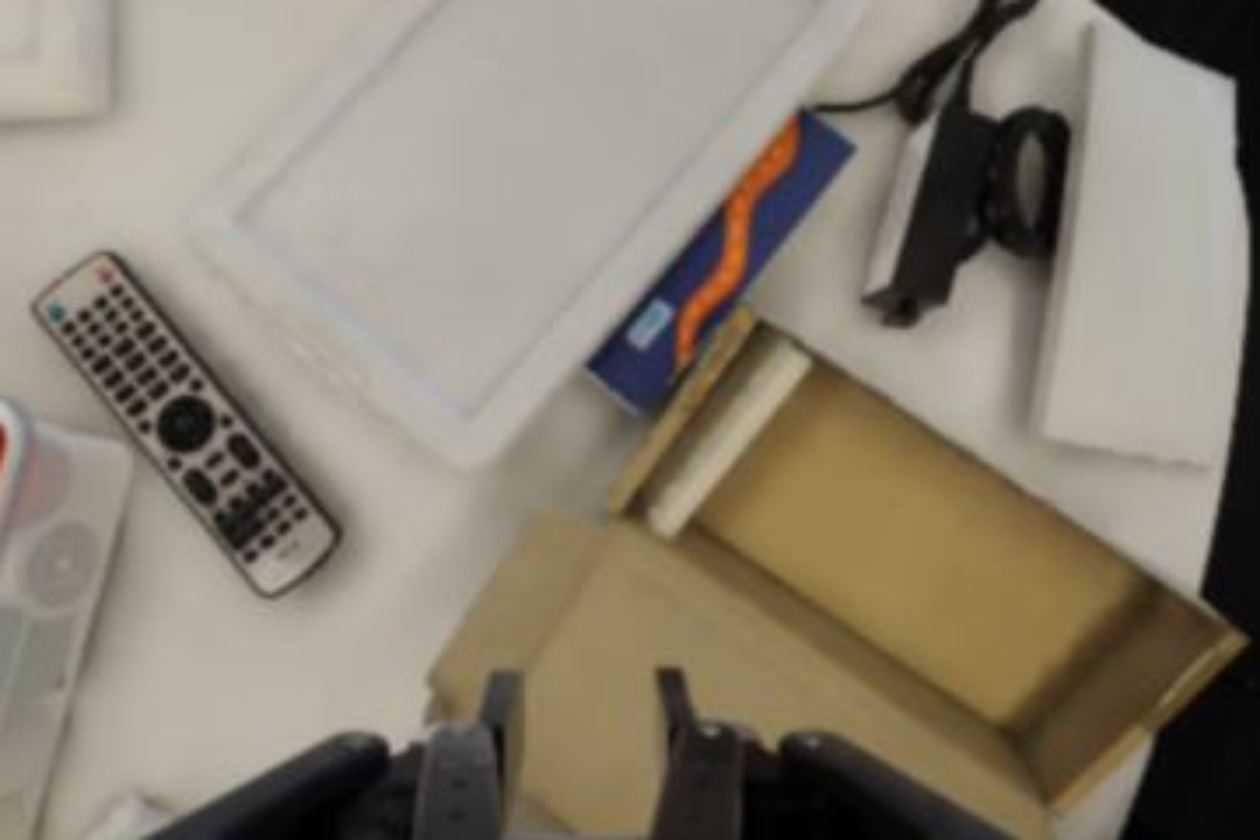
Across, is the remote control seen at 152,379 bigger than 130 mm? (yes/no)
no
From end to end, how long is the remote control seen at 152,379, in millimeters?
That's around 205 mm.
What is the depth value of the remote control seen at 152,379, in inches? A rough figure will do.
The remote control seen at 152,379 sits about 15 in away.
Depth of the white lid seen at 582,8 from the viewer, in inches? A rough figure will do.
I'd estimate 15 in.
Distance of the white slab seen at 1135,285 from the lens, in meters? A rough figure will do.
Somewhere near 0.39 m.
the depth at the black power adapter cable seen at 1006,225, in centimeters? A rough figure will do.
That's 38 cm.
